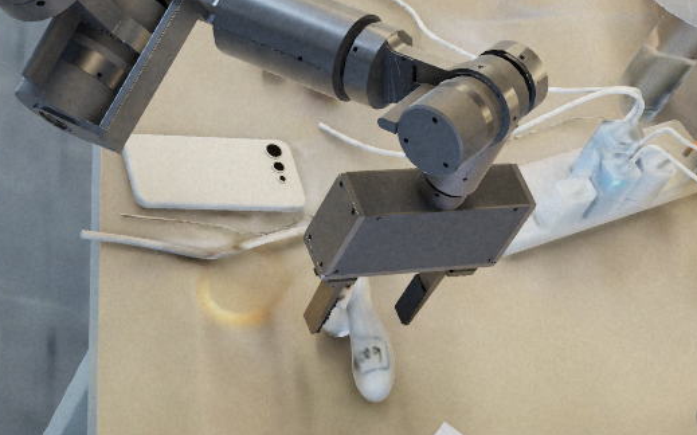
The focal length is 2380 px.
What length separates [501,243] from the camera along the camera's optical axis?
1.921m

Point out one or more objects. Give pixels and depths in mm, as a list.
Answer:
- white cord (148, 242): 1988 mm
- plugged charger (611, 180): 2138 mm
- phone (186, 185): 2039 mm

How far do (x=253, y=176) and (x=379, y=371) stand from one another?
0.226 metres

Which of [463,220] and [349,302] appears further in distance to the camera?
[349,302]

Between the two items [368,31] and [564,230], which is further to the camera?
[564,230]

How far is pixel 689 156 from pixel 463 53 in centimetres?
24.9

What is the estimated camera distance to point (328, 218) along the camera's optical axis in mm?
1850

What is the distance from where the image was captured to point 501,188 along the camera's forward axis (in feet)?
6.191

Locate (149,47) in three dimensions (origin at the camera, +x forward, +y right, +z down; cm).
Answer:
(183.4, -15.3, -13.1)

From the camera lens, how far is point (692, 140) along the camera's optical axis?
2.303 m

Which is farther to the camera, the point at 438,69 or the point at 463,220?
the point at 463,220

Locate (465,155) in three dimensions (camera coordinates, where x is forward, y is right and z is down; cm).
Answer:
(168.5, 8.3, -4.4)

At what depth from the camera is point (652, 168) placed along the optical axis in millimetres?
2174

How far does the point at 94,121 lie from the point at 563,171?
542 millimetres

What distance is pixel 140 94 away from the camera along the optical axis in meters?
1.838

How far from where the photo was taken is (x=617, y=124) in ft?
7.101

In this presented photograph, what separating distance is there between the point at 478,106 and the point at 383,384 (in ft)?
1.161

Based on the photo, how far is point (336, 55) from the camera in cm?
175.7
